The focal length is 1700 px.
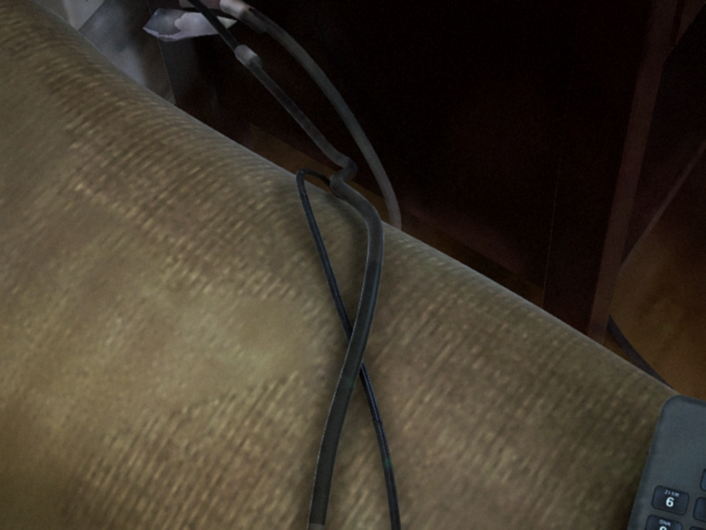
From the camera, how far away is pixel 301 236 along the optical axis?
24.46 inches

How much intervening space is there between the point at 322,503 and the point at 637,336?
2.779 ft

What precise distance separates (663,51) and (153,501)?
19.30 inches

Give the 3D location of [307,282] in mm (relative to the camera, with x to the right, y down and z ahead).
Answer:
(-16, 6, 603)

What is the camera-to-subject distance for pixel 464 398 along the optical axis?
1.908ft

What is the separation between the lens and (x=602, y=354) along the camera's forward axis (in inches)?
24.52

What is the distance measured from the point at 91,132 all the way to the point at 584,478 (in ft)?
0.734

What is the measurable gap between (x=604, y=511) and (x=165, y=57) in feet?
2.622

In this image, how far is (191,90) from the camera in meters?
1.312

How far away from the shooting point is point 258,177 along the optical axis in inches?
25.67

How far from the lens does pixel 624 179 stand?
105.2cm

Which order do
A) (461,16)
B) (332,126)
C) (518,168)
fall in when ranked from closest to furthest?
(461,16)
(518,168)
(332,126)

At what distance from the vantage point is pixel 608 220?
107.9 cm

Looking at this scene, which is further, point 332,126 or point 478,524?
point 332,126

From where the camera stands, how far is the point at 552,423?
58.1 cm

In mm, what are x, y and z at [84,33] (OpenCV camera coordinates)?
(-203, -174, 1280)
